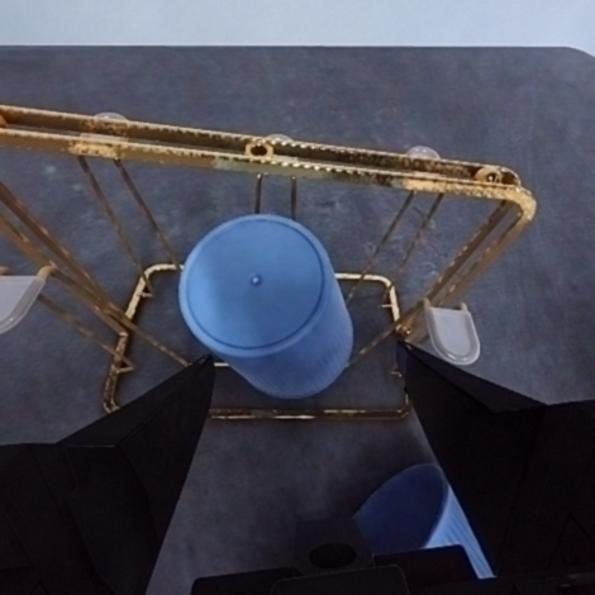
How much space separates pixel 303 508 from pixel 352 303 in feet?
0.53

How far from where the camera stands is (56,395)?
0.24 m

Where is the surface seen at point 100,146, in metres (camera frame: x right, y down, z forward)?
(-0.065, -0.051, 0.107)

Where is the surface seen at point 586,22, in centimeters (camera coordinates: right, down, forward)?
(62.7, -59.7, 57.8)

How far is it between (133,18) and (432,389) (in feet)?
2.06

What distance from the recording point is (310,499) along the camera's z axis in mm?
208

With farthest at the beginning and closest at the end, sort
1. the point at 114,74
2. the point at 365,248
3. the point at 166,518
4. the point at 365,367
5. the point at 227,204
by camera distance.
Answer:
the point at 114,74 → the point at 227,204 → the point at 365,248 → the point at 365,367 → the point at 166,518

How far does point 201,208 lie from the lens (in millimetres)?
327

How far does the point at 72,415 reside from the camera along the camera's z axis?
23.1 cm

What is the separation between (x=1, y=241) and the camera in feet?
0.98

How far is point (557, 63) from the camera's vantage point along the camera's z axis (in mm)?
543

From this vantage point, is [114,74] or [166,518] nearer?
[166,518]

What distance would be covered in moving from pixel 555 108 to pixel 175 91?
60.7cm

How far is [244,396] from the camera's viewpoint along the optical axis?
23.9 cm

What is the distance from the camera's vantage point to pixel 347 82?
461mm

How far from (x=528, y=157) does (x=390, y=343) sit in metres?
0.38

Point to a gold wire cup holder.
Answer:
[425,166]

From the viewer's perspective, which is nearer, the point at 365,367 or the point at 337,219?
the point at 365,367
